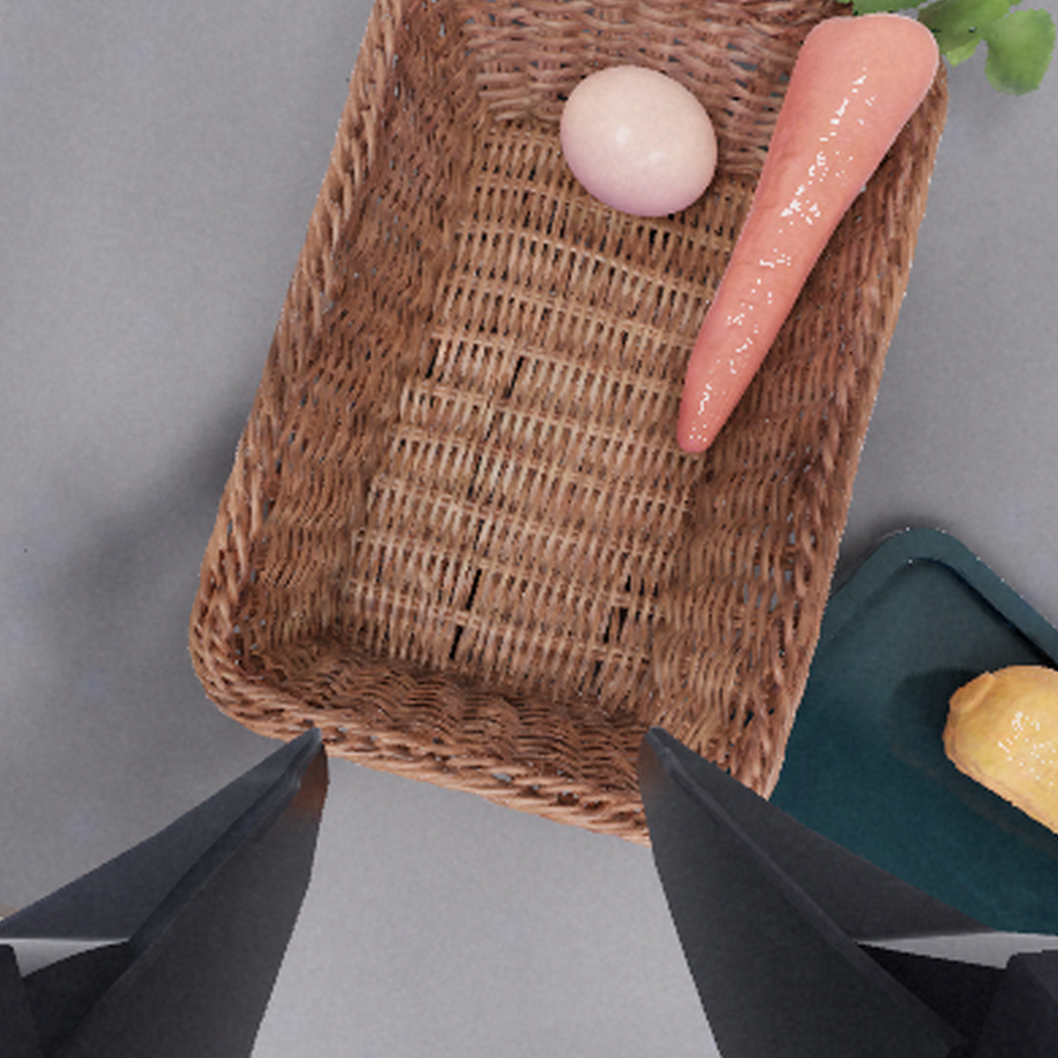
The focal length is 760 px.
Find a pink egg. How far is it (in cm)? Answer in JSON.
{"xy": [648, 163], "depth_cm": 26.7}
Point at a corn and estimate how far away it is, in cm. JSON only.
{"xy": [1029, 713], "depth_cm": 25.6}
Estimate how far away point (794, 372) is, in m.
0.273
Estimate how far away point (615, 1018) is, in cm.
29.9
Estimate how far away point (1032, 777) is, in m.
0.260
